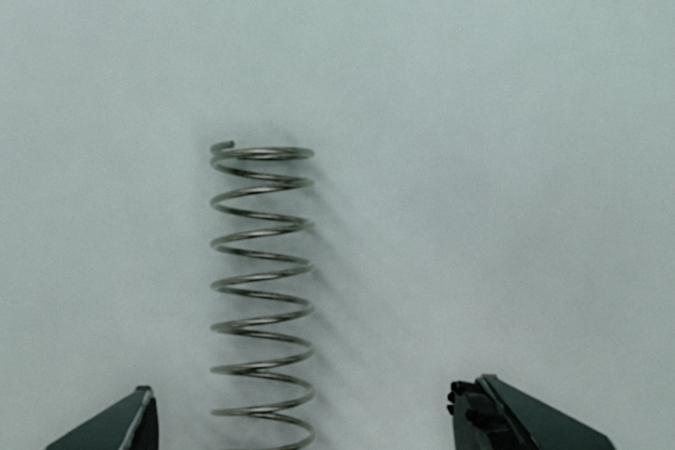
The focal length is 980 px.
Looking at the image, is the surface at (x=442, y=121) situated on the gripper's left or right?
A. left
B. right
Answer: B
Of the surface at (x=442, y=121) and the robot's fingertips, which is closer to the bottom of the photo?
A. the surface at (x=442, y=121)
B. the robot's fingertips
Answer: B
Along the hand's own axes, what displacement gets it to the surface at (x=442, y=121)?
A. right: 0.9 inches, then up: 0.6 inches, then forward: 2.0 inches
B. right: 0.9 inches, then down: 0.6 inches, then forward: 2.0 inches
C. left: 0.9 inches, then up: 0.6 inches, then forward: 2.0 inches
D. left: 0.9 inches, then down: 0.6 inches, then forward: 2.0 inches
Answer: A
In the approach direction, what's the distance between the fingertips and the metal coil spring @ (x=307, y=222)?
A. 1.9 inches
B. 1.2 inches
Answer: B
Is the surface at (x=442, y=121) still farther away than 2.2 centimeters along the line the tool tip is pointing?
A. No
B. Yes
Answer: B
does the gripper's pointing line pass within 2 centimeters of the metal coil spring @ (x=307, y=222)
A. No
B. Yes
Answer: B
